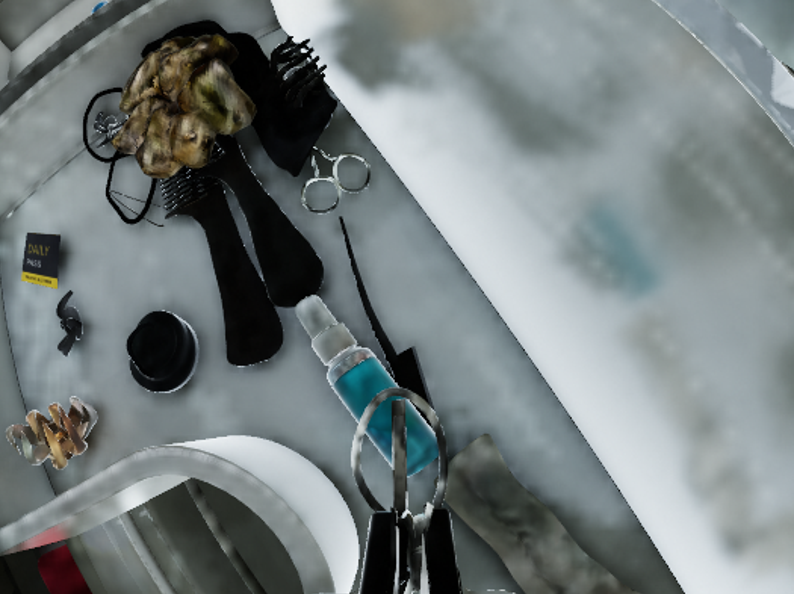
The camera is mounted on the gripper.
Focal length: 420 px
Question: Forward gap along the gripper's axis between gripper tips and the long flat strip located at (554,581)?
A) 5.1 centimeters B) 8.5 centimeters
Answer: A

Question: Forward gap along the gripper's axis between gripper tips and the black comb located at (300,277)?
A) 19.4 centimeters B) 13.8 centimeters C) 27.2 centimeters
Answer: B

Question: Forward gap along the gripper's axis between gripper tips and the gold brown scrunchie?
A) 16.3 centimeters B) 26.6 centimeters
Answer: A

Question: Forward gap along the gripper's axis between gripper tips and the brown hair clip?
A) 31.0 centimeters B) 7.1 centimeters C) 14.8 centimeters
Answer: B

Question: If you want to line up with the brown hair clip, is it a left or a right move?
A) left B) right
Answer: A

Question: For alignment with the gold brown scrunchie, is a left correction of the hand required?
A) Yes B) No
Answer: A

Question: Left/right offset of the black comb located at (300,277) with respect to the end effector?
A) 5.9 centimeters to the left B) 5.9 centimeters to the right
Answer: A

Question: Shift the hand to face the long flat strip located at (554,581): how much over and up or down?
A) 7.4 centimeters to the left; 10.0 centimeters down B) 7.4 centimeters to the right; 10.0 centimeters down C) 7.4 centimeters to the left; 10.0 centimeters up D) 7.4 centimeters to the right; 10.0 centimeters up
Answer: B

